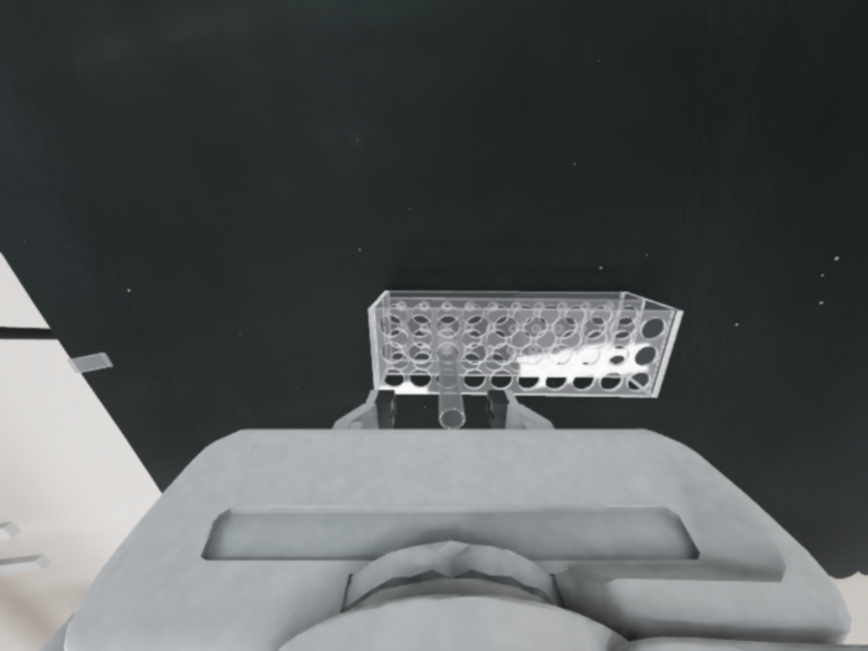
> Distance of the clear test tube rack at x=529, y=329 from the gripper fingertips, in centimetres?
13.2
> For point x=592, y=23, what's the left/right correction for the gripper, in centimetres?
right by 12.2
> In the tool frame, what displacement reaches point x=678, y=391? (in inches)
right by 11.1, down by 3.2, forward by 5.2
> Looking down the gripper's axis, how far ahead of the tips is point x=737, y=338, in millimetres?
132
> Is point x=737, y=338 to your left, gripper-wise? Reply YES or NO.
NO.
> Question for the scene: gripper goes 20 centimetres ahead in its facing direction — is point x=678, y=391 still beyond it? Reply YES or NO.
NO.
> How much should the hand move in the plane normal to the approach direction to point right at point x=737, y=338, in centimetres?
right by 32.6, down by 1.3
